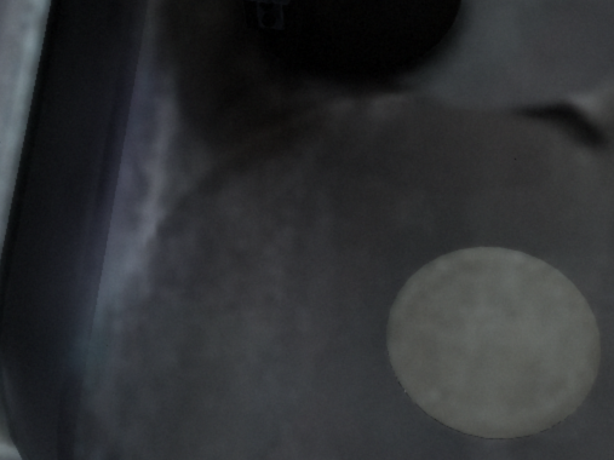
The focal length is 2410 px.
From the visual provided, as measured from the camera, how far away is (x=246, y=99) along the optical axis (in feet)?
3.079

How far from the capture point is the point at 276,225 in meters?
0.911

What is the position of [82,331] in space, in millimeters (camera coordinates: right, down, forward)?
(-81, 37, 871)

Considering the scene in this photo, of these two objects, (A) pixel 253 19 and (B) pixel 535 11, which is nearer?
(A) pixel 253 19

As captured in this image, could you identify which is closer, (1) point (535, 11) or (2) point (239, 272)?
(2) point (239, 272)

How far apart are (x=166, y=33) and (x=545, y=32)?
0.151 m

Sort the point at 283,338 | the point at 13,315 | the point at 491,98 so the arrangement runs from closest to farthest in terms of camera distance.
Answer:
1. the point at 13,315
2. the point at 283,338
3. the point at 491,98

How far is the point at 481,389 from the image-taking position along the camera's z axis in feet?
2.894

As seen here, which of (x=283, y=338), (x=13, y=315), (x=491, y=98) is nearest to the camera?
(x=13, y=315)

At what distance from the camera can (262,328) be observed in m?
0.889

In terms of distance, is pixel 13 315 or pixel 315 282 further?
pixel 315 282

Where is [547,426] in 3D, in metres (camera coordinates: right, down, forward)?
(0.088, 0.072, 0.876)

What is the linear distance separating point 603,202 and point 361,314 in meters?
0.107

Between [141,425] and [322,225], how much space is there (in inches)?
4.24

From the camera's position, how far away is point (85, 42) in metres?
0.845

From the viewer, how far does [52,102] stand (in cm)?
79.6

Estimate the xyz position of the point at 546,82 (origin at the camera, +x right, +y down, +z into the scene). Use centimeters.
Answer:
(9.5, -5.8, 95.1)

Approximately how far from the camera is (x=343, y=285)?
0.900 m

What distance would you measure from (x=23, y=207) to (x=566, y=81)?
0.903 feet

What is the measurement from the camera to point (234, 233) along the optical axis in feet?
2.981

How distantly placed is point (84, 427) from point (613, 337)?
199 millimetres

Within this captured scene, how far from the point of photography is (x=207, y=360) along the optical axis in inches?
34.70

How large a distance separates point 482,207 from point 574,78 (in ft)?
0.237
